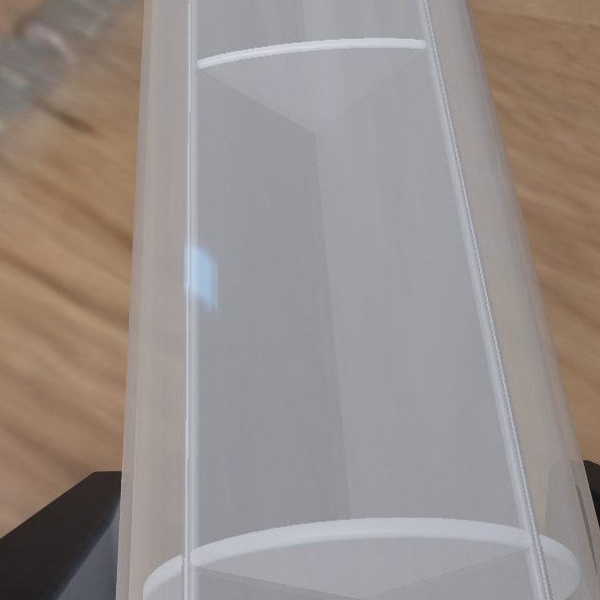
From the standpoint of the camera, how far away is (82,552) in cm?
8.1

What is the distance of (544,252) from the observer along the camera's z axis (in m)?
0.170

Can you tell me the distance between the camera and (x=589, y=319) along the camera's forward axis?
0.536ft

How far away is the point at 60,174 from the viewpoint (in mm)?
175

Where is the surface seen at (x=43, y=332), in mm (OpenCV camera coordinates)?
(-44, 6, 158)

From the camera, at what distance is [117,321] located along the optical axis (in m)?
0.159

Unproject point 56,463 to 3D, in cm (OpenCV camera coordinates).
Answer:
(-3.8, 2.5, 14.6)

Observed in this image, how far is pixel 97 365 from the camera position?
0.155 metres

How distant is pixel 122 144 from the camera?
0.590ft

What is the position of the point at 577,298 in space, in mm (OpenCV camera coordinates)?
(48, -1, 166)

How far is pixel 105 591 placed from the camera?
3.45 inches

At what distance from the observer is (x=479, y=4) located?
0.204 metres
